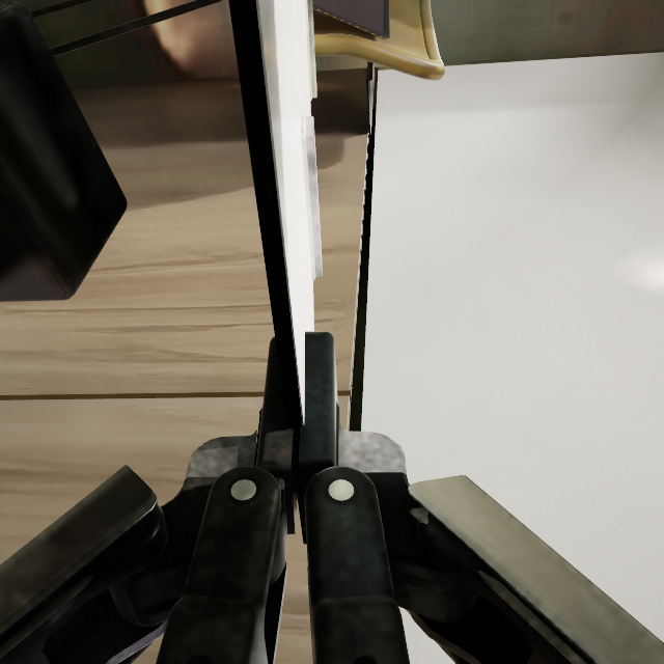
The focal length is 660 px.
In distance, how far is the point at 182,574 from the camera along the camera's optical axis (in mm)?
105

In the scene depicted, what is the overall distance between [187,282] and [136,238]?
137 millimetres

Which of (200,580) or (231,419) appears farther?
(231,419)

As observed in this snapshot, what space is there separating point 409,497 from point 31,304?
659mm

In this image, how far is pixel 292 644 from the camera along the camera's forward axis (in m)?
0.37

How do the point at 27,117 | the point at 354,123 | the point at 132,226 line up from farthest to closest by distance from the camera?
the point at 354,123 → the point at 132,226 → the point at 27,117

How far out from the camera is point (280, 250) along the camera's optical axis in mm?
91

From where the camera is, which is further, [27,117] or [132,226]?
[132,226]

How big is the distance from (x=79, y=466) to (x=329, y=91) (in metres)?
0.90

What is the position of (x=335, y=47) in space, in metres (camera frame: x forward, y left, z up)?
(0.838, -0.005, 0.364)

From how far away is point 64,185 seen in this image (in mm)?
86

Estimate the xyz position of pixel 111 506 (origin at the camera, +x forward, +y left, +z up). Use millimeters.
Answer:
(103, 35, -28)

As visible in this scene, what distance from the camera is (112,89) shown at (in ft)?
4.31

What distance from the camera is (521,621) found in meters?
0.09

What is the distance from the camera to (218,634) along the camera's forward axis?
0.09 meters

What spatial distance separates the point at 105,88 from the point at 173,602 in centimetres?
139.7

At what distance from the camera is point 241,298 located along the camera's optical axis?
2.162 feet
